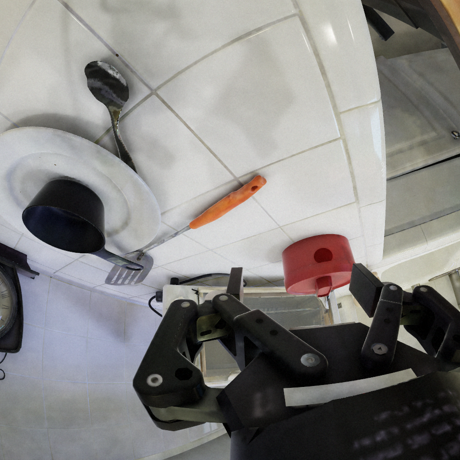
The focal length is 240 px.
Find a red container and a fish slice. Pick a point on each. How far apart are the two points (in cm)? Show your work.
Red container: pixel (303, 272), depth ≈ 32.5 cm
Fish slice: pixel (228, 205), depth ≈ 23.0 cm
Difference across the image ≈ 12.4 cm
Depth difference = 32.5 − 23.0 = 9.5 cm
Straight-line distance = √(difference across the image² + depth difference²) = √(12.4² + 9.5²) = 15.6 cm
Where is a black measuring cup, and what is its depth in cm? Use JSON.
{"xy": [56, 204], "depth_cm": 14.5}
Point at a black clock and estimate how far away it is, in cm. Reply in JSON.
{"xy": [4, 310], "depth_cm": 22.4}
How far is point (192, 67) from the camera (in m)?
0.12
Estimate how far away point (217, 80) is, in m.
0.13
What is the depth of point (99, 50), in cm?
9.5
